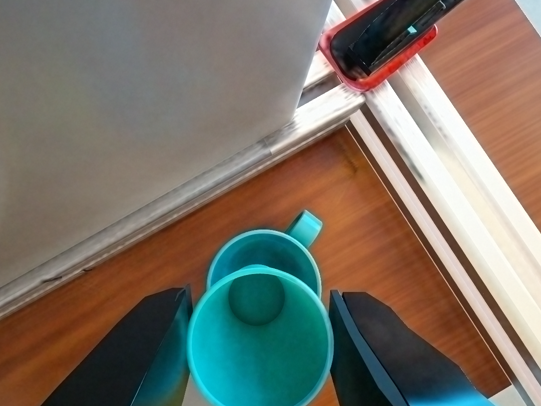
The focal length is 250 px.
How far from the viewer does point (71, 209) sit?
0.289ft

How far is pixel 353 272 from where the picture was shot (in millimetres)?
173

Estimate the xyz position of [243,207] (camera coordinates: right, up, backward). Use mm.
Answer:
(-20, -3, -174)

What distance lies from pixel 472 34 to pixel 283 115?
6.89 inches

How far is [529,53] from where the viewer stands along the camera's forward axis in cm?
19.5

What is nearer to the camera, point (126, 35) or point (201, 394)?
point (126, 35)

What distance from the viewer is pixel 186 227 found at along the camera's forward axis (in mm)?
171

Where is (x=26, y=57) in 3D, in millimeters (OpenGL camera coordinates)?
(-38, 23, -37)

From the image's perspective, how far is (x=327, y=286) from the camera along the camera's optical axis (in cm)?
17.1

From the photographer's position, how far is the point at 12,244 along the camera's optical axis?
0.286 ft

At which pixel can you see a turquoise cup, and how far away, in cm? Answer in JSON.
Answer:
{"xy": [263, 327], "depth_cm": 11.5}

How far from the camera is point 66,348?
0.16m

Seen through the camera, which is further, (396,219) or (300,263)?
(396,219)

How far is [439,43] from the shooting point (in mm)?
193

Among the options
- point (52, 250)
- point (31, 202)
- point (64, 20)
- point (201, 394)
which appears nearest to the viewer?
point (64, 20)

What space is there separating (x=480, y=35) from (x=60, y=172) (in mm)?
269

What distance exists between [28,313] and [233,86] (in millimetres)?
208

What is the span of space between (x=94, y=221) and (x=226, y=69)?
0.09 m
